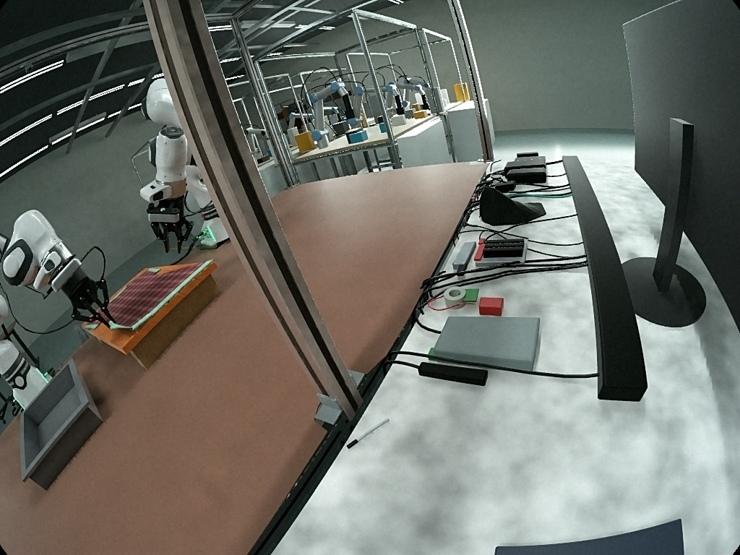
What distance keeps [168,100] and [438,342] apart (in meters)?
1.020

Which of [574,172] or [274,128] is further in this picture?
[274,128]

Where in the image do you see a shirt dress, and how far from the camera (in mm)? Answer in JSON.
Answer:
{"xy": [165, 287], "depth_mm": 758}

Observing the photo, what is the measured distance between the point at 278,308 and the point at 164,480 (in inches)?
14.58

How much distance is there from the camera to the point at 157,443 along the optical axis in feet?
1.386

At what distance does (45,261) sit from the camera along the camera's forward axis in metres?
0.430

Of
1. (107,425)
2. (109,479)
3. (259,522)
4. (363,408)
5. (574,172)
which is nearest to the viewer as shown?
(259,522)

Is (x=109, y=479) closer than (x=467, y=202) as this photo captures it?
Yes

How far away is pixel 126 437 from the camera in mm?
442

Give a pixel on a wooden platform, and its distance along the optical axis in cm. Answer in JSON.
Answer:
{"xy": [149, 335], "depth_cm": 63.7}

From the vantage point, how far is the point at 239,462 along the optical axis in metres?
0.372

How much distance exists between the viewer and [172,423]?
0.460 meters

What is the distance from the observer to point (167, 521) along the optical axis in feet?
0.951

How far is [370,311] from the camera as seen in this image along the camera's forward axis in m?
0.597

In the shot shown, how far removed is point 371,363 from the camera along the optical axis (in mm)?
478

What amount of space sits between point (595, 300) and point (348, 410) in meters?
0.419

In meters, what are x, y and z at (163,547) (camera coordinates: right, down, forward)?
(-0.286, 0.374, 0.252)

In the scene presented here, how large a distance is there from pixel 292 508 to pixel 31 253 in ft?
2.454

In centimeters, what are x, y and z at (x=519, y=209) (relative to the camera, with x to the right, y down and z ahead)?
(38.3, -17.5, 73.4)

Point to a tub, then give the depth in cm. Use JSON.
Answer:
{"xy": [64, 417], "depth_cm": 51.4}
